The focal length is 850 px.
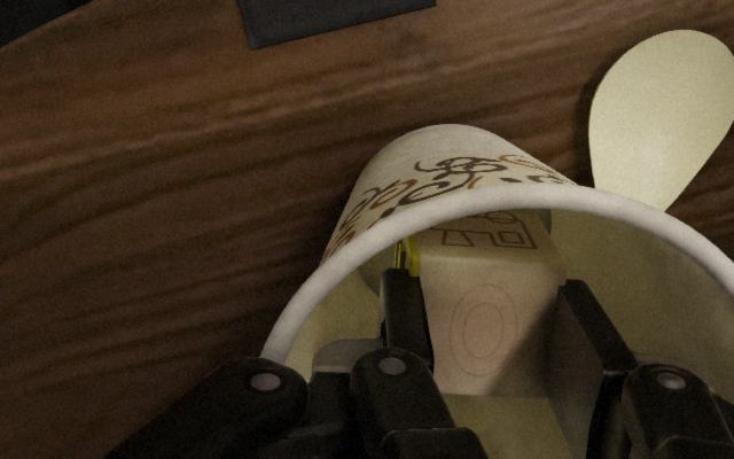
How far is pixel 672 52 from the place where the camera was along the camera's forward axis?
0.219 m

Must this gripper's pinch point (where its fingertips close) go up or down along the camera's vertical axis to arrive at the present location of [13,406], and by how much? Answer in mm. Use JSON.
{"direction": "down", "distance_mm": 37}

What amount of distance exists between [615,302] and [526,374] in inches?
1.54

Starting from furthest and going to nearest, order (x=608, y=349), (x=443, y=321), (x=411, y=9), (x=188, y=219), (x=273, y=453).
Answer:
1. (x=188, y=219)
2. (x=411, y=9)
3. (x=443, y=321)
4. (x=608, y=349)
5. (x=273, y=453)

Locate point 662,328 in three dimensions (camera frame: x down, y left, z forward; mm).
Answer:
(20, -60, 173)

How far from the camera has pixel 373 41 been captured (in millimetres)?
226

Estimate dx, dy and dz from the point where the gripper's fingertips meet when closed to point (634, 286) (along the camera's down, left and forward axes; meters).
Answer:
(-0.005, -0.036, 0.013)

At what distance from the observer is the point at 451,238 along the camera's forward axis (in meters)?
0.168

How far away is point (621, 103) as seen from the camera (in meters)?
0.230

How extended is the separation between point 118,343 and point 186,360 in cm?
2.1

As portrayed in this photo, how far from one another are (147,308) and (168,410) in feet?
0.489

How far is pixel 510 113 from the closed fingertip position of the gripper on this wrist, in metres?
0.081

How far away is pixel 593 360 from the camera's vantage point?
5.47 inches

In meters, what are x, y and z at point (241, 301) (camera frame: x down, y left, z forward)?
(0.021, 0.037, 0.252)

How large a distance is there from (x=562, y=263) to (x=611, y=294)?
4.2 centimetres

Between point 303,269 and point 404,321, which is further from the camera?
point 303,269

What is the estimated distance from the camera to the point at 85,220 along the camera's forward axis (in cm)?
24.2

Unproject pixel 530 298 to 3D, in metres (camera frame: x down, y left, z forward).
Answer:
(0.013, -0.031, 0.163)

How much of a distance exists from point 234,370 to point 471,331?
60 millimetres

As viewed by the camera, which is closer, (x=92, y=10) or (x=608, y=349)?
(x=608, y=349)

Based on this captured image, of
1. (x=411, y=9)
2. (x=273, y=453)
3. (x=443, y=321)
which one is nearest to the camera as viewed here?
(x=273, y=453)

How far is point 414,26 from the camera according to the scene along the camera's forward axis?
225 millimetres

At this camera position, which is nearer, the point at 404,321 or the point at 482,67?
the point at 404,321

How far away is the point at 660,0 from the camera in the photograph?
223 millimetres

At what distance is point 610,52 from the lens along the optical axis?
0.748ft

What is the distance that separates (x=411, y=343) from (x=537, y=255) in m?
0.041

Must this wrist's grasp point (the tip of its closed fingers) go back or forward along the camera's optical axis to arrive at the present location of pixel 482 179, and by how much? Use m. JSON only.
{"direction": "back", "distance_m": 0.025}
